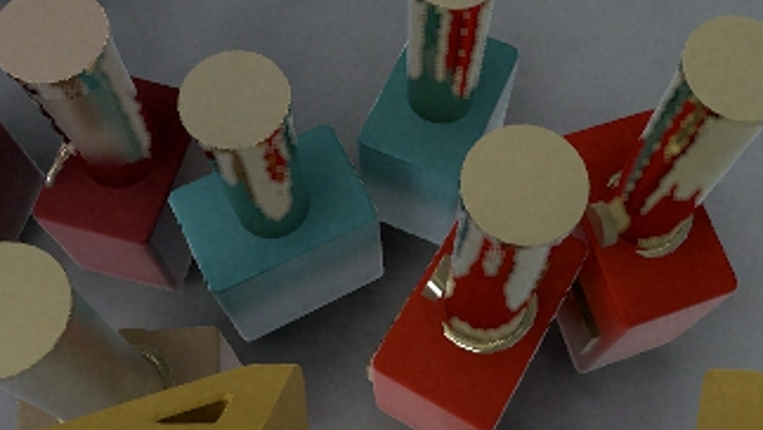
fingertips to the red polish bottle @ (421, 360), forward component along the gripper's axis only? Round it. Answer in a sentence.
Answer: The gripper's remaining advance to be level with the red polish bottle @ (421, 360) is 0.05 metres.
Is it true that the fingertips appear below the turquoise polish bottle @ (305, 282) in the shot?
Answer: Yes.
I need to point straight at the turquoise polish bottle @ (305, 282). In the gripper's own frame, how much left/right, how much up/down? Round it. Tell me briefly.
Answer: Go 0.04 metres left and 0.05 metres down.
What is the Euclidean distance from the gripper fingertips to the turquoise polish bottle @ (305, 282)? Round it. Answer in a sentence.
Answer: Right now, the turquoise polish bottle @ (305, 282) is 0.10 metres from the gripper tips.
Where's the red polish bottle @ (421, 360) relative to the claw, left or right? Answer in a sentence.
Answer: Relative to my fingers, the red polish bottle @ (421, 360) is on my left.
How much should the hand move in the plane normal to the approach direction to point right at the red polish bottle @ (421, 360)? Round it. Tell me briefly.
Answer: Shift 0.01 metres left and 0.04 metres down.
